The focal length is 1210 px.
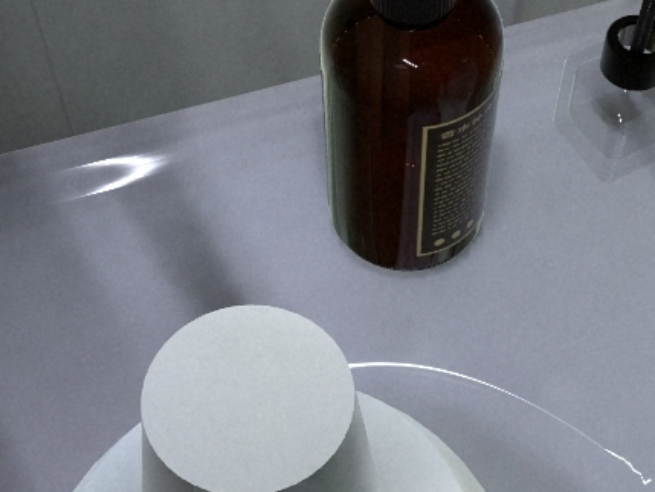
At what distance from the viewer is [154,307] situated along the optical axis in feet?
1.741

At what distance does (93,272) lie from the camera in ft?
1.774

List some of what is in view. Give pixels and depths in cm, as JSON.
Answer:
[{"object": "brown glass refill bottle", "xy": [405, 174], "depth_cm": 46.9}, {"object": "small clear glass diffuser bottle", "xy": [638, 90], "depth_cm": 52.6}]

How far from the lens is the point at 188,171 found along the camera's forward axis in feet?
1.863

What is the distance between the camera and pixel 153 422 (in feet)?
0.147

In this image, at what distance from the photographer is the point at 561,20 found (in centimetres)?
60.1

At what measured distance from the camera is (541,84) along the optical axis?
1.943 feet

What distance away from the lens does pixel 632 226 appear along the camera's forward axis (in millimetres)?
546

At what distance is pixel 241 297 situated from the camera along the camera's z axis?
53.3cm
